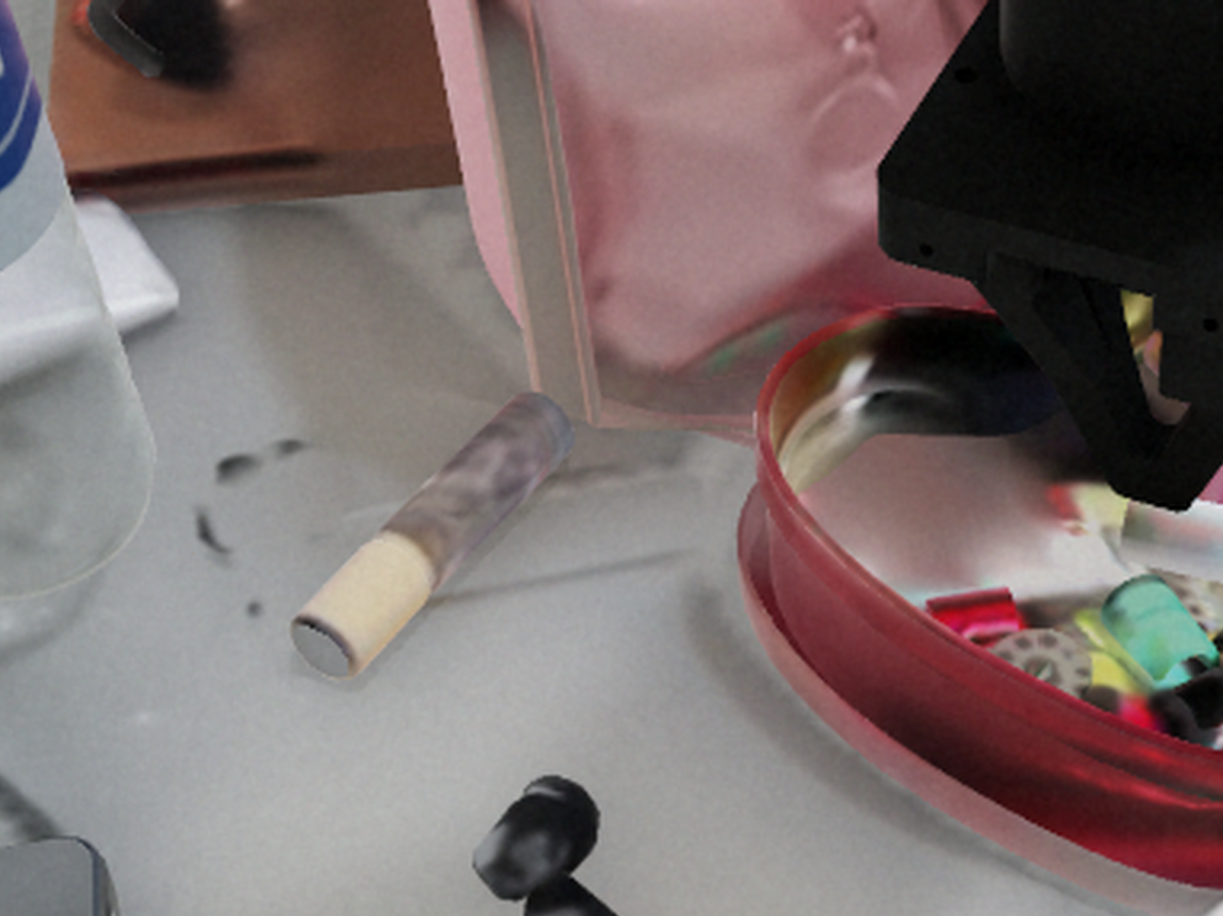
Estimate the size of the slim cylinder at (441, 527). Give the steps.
Real span ≈ 7.3 cm
Endpoints: (307, 663), (561, 408)
Span in pixels = √((561 - 307)² + (663 - 408)²) = 360 px
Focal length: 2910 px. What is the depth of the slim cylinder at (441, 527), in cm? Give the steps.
Depth = focal length · real span / span in pixels = 2910 · 7.3 / 360 = 59.0 cm
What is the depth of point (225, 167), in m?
0.634
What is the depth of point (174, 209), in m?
0.640
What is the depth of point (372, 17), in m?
0.671
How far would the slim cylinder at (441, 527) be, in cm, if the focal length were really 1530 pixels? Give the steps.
Depth = focal length · real span / span in pixels = 1530 · 7.3 / 360 = 31.0 cm
